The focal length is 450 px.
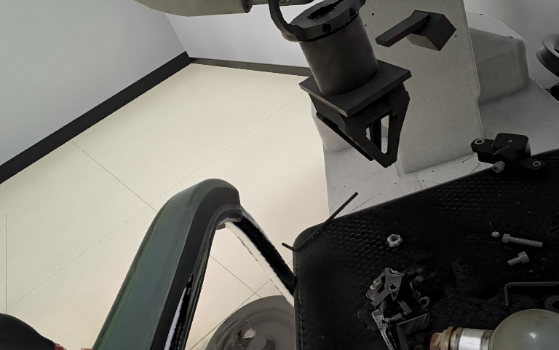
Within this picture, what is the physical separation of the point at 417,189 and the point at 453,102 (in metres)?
0.176

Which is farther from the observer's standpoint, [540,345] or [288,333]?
[288,333]

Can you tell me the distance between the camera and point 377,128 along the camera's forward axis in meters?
0.462

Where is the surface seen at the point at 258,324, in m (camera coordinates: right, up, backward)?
(-0.050, -0.348, -1.049)

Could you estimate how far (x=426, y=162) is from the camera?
905 millimetres

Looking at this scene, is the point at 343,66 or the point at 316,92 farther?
the point at 316,92

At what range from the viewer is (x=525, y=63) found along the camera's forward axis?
968mm

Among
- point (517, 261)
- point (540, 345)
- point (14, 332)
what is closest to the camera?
point (540, 345)

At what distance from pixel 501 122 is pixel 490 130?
3.1cm

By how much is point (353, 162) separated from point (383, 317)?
664 mm

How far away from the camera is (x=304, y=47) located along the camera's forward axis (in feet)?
1.255

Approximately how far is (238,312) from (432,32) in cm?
84.5

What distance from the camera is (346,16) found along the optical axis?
357 millimetres

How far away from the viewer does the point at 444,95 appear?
2.703ft

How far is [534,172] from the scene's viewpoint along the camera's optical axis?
47.2 cm

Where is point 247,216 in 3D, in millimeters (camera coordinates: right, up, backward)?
(-30, -39, -425)

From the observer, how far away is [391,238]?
19.23 inches
